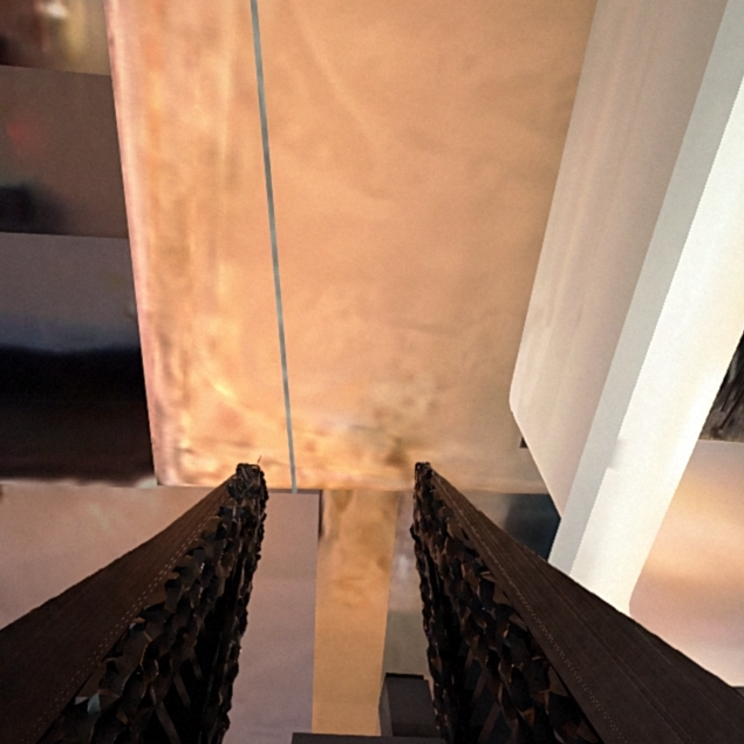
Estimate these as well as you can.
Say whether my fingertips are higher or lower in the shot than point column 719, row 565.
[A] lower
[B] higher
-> B
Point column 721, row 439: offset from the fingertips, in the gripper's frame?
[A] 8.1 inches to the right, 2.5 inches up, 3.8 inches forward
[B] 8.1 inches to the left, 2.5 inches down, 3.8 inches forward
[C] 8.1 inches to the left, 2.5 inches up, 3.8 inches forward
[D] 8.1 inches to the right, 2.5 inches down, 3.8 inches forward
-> D
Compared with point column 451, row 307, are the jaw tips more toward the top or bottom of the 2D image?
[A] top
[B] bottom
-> B
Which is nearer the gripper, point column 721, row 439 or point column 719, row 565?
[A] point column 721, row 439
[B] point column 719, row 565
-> B
